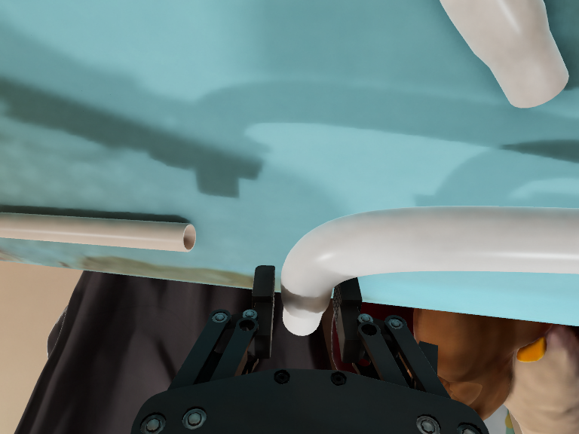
Question: Hey, which is nearer the camera, point column 145, row 236 or point column 147, row 115?
Options: point column 145, row 236 | point column 147, row 115
Answer: point column 147, row 115

Question: which one is more distant point column 369, row 227 or point column 179, row 161
Options: point column 369, row 227 | point column 179, row 161
Answer: point column 179, row 161

Question: How far away does point column 303, row 87 sit from the point where this was shot?
Options: 57 millimetres | 81 millimetres | 162 millimetres | 114 millimetres
Answer: 162 millimetres

Question: Tell me the distance from the camera to point column 243, row 338.
Options: 132 millimetres | 269 millimetres | 548 millimetres
Answer: 132 millimetres

Question: How far away from the viewer does point column 299, row 276 sit?
Options: 86 millimetres | 137 millimetres
Answer: 137 millimetres

